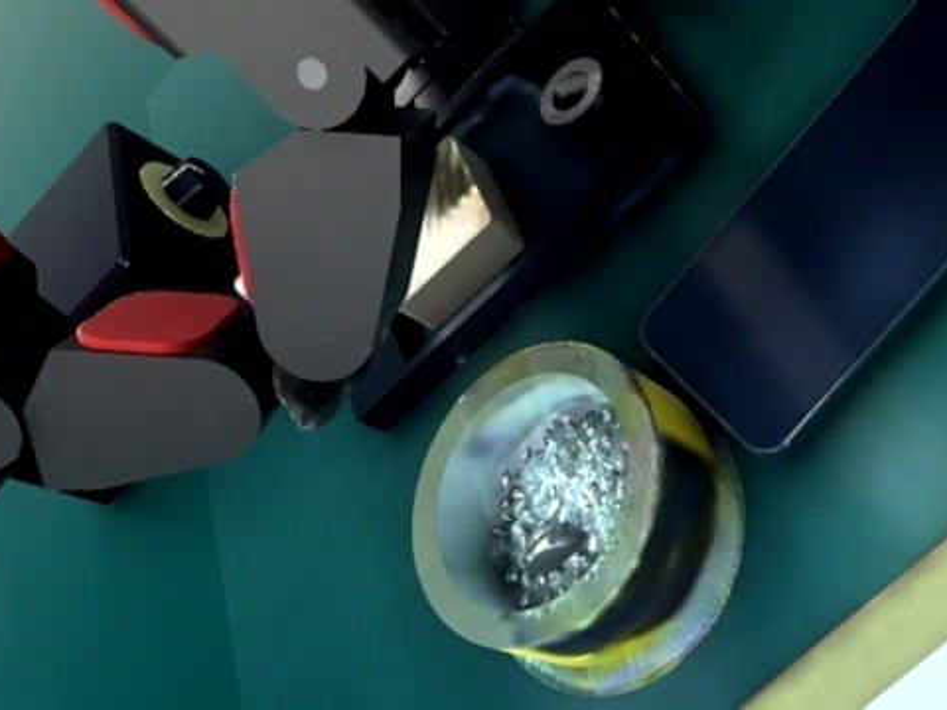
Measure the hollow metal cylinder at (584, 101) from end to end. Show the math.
Physical size ≈ 2.9 cm
Endpoints: (556, 130), (611, 75)
Apparent size = √((611 − 556)² + (130 − 75)²) = 78 px
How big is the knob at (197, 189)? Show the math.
Physical size ≈ 2.6 cm
Endpoints: (175, 167), (216, 208)
Apparent size = √((216 − 175)² + (208 − 167)²) = 58 px
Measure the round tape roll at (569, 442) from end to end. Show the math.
Physical size ≈ 10.9 cm
Endpoints: (434, 438), (725, 602)
Apparent size = √((725 − 434)² + (602 − 438)²) = 334 px
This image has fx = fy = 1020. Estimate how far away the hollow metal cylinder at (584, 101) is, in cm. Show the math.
Distance from the camera = focal length × physical size ÷ apparent size = 1020 × 2.9 ÷ 78 = 37.9 cm
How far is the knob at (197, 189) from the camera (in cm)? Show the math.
Distance from the camera = focal length × physical size ÷ apparent size = 1020 × 2.6 ÷ 58 = 45.7 cm
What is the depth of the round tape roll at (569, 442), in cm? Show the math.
Distance from the camera = focal length × physical size ÷ apparent size = 1020 × 10.9 ÷ 334 = 33.3 cm
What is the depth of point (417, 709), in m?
0.350
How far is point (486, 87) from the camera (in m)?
0.437
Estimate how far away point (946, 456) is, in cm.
27.2
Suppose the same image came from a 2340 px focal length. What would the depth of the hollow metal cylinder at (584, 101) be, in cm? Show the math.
Distance from the camera = focal length × physical size ÷ apparent size = 2340 × 2.9 ÷ 78 = 87.0 cm
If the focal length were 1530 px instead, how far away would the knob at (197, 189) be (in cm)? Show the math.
Distance from the camera = focal length × physical size ÷ apparent size = 1530 × 2.6 ÷ 58 = 68.6 cm
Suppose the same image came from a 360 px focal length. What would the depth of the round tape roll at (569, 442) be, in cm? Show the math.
Distance from the camera = focal length × physical size ÷ apparent size = 360 × 10.9 ÷ 334 = 11.7 cm
